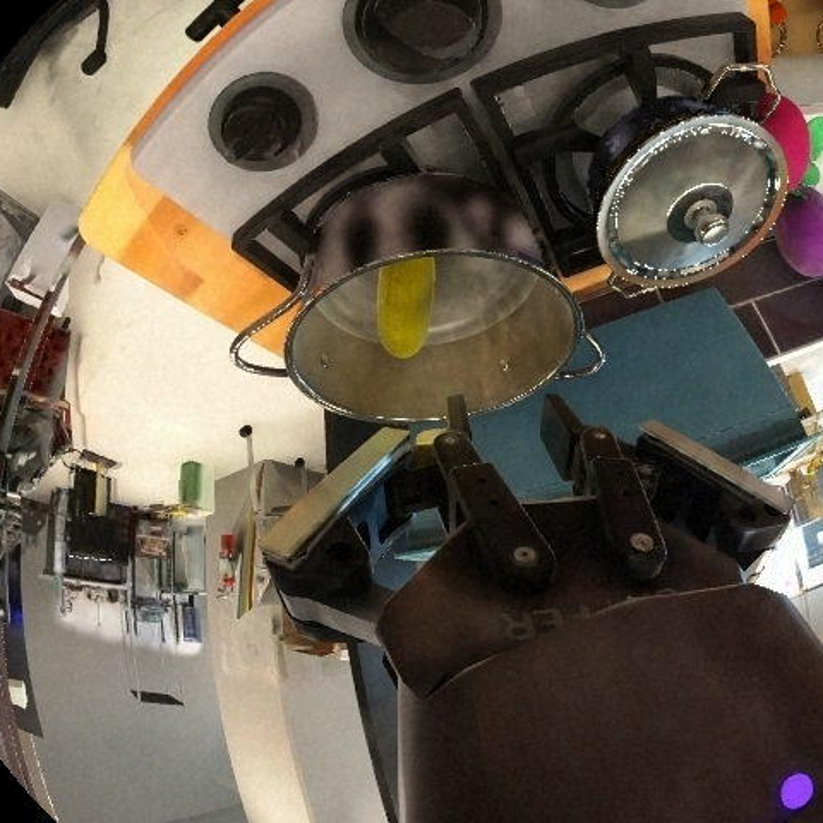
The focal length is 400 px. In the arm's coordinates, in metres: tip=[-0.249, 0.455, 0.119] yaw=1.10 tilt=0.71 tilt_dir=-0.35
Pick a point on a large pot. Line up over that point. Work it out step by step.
Large pot: pixel (479, 345)
Going straight down, the gripper lands at: (472, 272)
Gap right in the picture ≈ 0.004 m
Gap up in the picture ≈ -0.044 m
Picture right, in the arm's axes = (cos(yaw), sin(yaw)) = (cos(1.10), sin(1.10)) = (0.454, 0.891)
Picture up, in the arm's axes = (-sin(yaw), cos(yaw)) = (-0.891, 0.454)
Move = gap right × picture right + gap up × picture up = 0.004 × (0.454, 0.891) + (-0.044) × (-0.891, 0.454) = (0.041, -0.016) m
Goal = tip + move = (-0.249, 0.455) + (0.041, -0.016) = (-0.208, 0.439) m
Length of the move = √(0.041² + (-0.016)²) = 0.044 m
Lined up already (within 0.02 m)? 0.044 ≥ 0.02, so no
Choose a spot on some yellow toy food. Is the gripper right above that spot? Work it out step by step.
Yellow toy food: pixel (395, 328)
Going straight down, the gripper lands at: (472, 272)
Gap right in the picture ≈ -0.043 m
Gap up in the picture ≈ -0.005 m
Picture right, in the arm's axes = (cos(yaw), sin(yaw)) = (cos(1.10), sin(1.10)) = (0.454, 0.891)
Picture up, in the arm's axes = (-sin(yaw), cos(yaw)) = (-0.891, 0.454)
Move = gap right × picture right + gap up × picture up = -0.043 × (0.454, 0.891) + (-0.005) × (-0.891, 0.454) = (-0.015, -0.041) m
Goal = tip + move = (-0.249, 0.455) + (-0.015, -0.041) = (-0.264, 0.414) m
Length of the move = √((-0.015)² + (-0.041)²) = 0.044 m
Lined up (within 0.02 m)? 0.044 ≥ 0.02, so no
